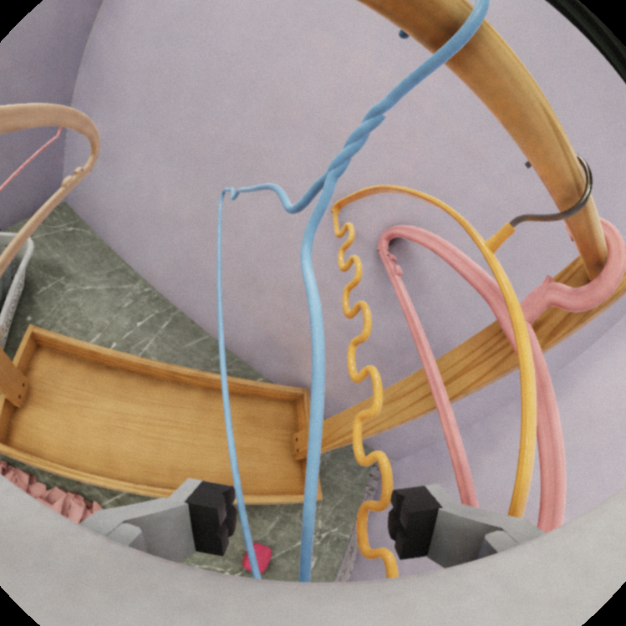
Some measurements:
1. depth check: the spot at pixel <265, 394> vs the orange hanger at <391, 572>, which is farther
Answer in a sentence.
Between the spot at pixel <265, 394> and the orange hanger at <391, 572>, the object deeper in the scene is the spot at pixel <265, 394>.
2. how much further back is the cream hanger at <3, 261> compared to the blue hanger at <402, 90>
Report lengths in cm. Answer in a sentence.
The depth gap between the blue hanger at <402, 90> and the farther cream hanger at <3, 261> is 5.6 cm.
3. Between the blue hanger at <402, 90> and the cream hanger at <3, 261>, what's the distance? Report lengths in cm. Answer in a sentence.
The actual distance between the blue hanger at <402, 90> and the cream hanger at <3, 261> is close to 25.8 cm.
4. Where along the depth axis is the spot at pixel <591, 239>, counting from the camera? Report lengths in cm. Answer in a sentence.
From where the picture was taken, the spot at pixel <591, 239> is about 10.3 cm away.
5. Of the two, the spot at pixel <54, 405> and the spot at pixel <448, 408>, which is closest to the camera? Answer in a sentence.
The spot at pixel <54, 405> and the spot at pixel <448, 408> differ in depth, and the closer of them is the spot at pixel <448, 408>.
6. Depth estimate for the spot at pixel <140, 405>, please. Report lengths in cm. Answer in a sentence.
The spot at pixel <140, 405> appears at a camera distance of 41.1 cm.
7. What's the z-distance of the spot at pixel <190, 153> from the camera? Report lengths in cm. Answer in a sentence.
The z-distance from the camera to the spot at pixel <190, 153> is 38.8 cm.
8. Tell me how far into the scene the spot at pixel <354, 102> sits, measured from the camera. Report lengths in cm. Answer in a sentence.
The distance from the camera to the spot at pixel <354, 102> is 28.2 cm.
